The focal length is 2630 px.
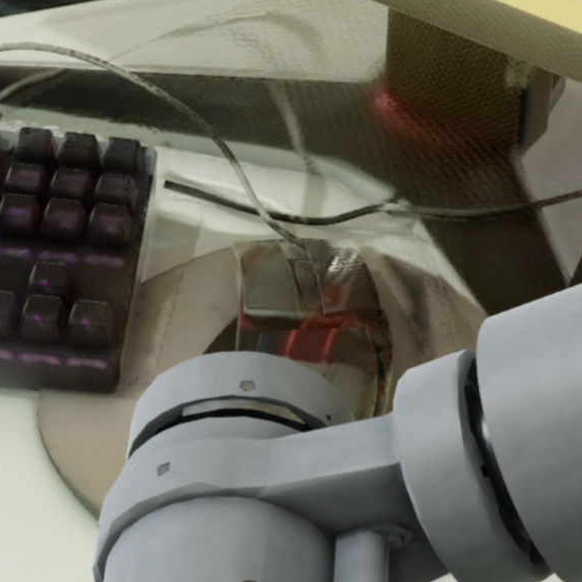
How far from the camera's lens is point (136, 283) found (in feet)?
3.655

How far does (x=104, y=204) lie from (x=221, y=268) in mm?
63

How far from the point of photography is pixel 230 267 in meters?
1.148

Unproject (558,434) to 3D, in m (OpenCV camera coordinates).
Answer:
(0.063, 0.034, 0.621)

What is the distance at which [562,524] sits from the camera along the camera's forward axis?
626 mm

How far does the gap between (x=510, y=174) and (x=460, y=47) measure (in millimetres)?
61

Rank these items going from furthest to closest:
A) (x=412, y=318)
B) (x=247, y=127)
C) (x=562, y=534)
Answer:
(x=247, y=127) → (x=412, y=318) → (x=562, y=534)

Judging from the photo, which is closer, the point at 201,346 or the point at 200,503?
the point at 200,503

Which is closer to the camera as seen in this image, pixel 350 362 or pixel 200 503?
pixel 200 503

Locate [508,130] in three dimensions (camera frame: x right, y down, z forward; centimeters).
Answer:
(9.9, -7.3, 119.6)

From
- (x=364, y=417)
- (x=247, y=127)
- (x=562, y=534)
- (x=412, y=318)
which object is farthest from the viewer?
(x=247, y=127)

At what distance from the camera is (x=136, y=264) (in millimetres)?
1108

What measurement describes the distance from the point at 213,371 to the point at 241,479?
47 mm

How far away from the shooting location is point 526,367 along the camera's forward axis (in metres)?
0.629

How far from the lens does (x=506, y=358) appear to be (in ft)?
2.079

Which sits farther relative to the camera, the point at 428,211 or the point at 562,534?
the point at 428,211

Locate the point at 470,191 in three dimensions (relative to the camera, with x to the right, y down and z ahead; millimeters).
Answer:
(80, -45, 1179)

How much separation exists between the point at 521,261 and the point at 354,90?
5.36 inches

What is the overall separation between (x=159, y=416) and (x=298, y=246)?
447 millimetres

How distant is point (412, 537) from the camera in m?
0.667

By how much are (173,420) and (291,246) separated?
468mm

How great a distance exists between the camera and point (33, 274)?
1084 mm

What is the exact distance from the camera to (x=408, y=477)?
25.21 inches
